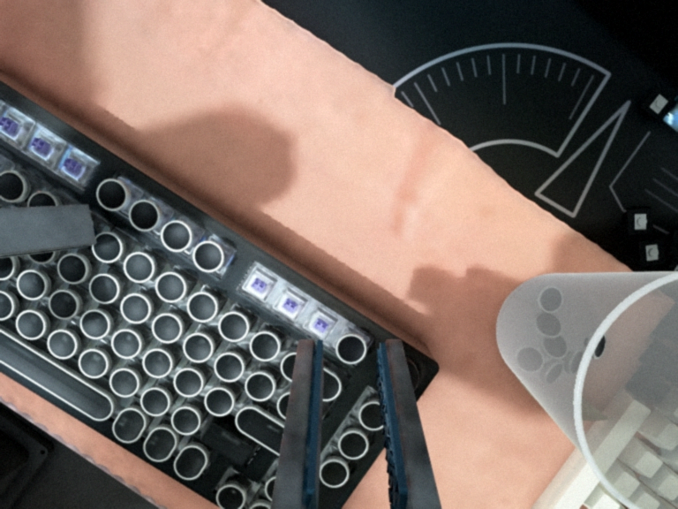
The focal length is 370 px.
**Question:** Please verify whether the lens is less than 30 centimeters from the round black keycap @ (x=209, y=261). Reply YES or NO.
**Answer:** YES

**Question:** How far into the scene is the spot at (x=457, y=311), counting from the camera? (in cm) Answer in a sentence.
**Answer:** Along the camera's viewing axis, the spot at (x=457, y=311) is 22.5 centimeters out.

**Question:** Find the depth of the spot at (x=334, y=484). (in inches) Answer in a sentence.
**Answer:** From the lens, the spot at (x=334, y=484) is about 7.8 inches away.

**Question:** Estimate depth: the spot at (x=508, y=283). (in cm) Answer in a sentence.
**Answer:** Relative to the camera, the spot at (x=508, y=283) sits at a depth of 22.4 centimeters.

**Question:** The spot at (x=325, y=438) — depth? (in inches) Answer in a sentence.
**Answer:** The spot at (x=325, y=438) is at a depth of 8.0 inches.

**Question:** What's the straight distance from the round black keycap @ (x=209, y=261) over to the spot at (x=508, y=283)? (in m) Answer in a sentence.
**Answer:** The round black keycap @ (x=209, y=261) and the spot at (x=508, y=283) are 0.174 meters apart.

